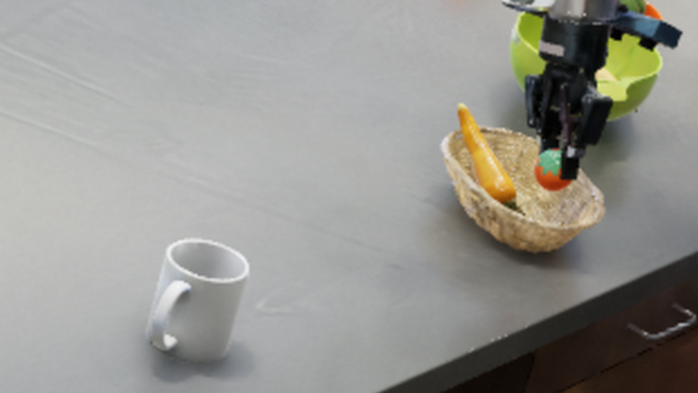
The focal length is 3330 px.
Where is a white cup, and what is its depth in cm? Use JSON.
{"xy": [203, 326], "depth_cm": 322.1}
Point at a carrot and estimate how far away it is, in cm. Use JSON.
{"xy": [483, 169], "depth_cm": 371.8}
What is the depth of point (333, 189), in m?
3.68
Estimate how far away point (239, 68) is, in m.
3.90
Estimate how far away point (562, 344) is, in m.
3.68
